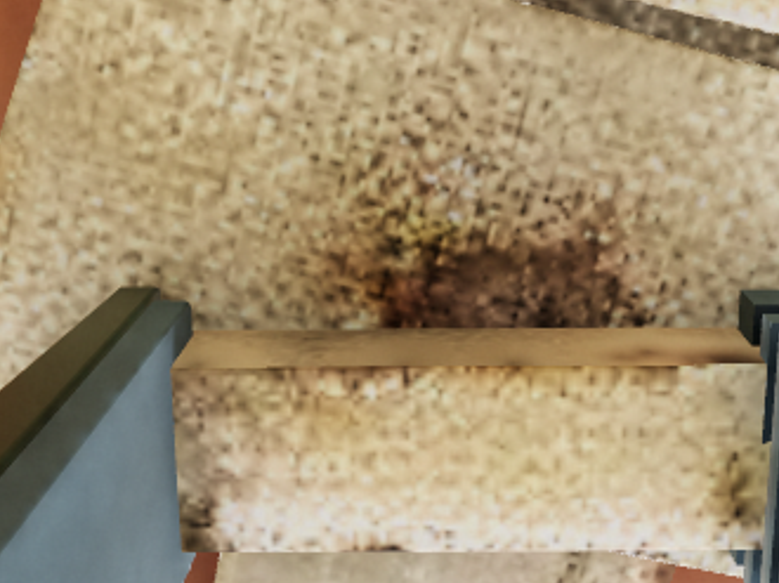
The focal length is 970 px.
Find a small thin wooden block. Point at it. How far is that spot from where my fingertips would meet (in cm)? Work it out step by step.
Where the fingertips would meet: pixel (470, 419), depth: about 8.6 cm
Small thin wooden block: pixel (688, 426), depth: about 7.7 cm
Forward = object depth - fingertip depth = 7.7 - 8.6 = -0.9 cm
Right of the fingertips: about 1.7 cm
Down from the fingertips: about -0.1 cm
Total distance = sqrt(forward^2 + right^2 + down^2) = sqrt((-0.9)^2 + 1.7^2 + (-0.1)^2) = 1.9 cm
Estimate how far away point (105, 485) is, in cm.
6.2
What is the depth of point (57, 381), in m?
0.065
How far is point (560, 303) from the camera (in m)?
0.086
